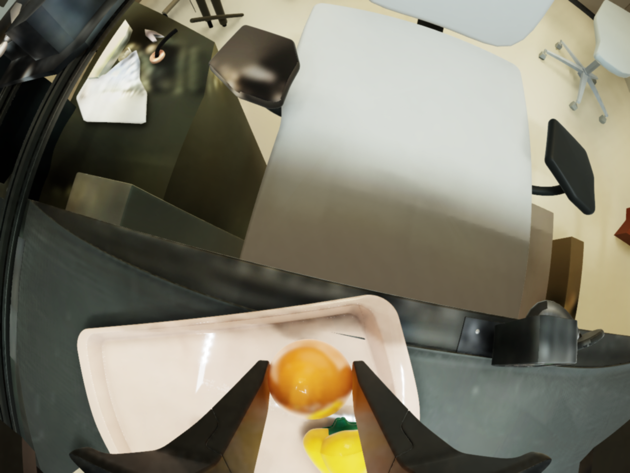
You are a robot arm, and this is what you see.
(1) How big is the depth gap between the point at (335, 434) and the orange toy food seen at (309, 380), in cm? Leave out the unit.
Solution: 5.5
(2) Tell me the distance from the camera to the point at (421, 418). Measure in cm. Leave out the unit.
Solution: 14.5
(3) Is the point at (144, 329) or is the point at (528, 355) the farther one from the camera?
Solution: point at (144, 329)
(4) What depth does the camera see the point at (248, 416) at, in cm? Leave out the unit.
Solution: 7.1
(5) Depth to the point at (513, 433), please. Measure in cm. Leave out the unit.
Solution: 14.0
